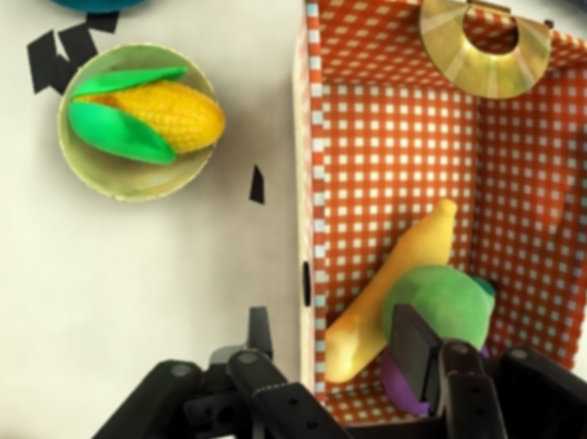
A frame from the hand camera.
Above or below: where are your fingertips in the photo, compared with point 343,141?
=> below
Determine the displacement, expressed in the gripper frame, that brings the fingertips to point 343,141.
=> 2.8 centimeters right, 6.5 centimeters up, 12.5 centimeters forward
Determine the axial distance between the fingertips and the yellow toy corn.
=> ~5.7 centimeters
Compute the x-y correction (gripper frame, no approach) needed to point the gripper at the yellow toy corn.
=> 8.0 centimeters left, 8.3 centimeters up
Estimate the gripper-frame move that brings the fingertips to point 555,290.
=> 16.2 centimeters right, 1.2 centimeters down, 7.0 centimeters forward
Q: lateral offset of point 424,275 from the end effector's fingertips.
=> 6.4 centimeters right
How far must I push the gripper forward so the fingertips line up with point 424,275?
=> ~6.4 centimeters
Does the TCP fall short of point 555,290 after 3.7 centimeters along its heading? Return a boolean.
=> true
